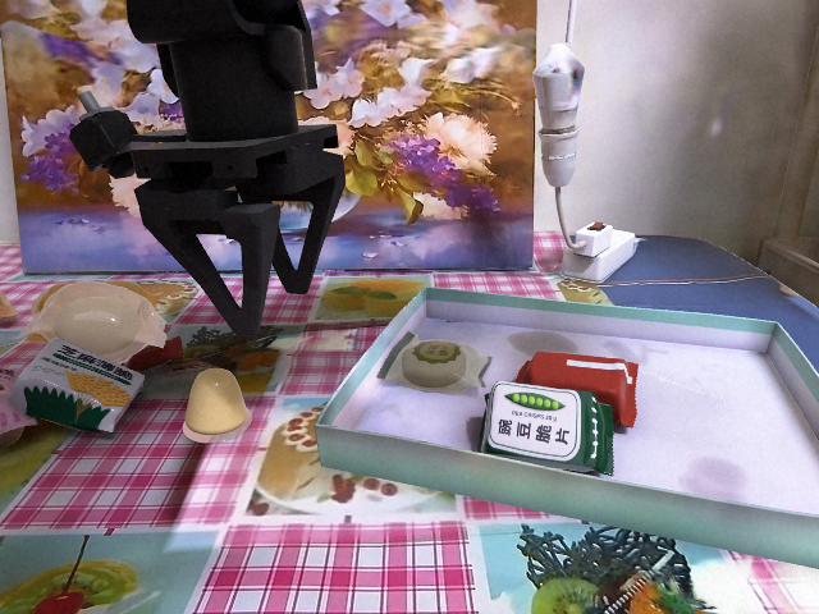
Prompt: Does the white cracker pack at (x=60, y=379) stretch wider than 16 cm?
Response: nope

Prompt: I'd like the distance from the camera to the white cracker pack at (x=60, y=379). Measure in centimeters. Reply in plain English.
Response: The white cracker pack at (x=60, y=379) sits about 36.2 cm away.

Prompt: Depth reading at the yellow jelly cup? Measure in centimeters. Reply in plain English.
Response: It's about 36.4 cm away.

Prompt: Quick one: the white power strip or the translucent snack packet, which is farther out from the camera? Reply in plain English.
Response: The white power strip, by depth.

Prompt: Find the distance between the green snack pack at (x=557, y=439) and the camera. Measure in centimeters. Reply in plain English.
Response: Somewhere near 31.8 cm.

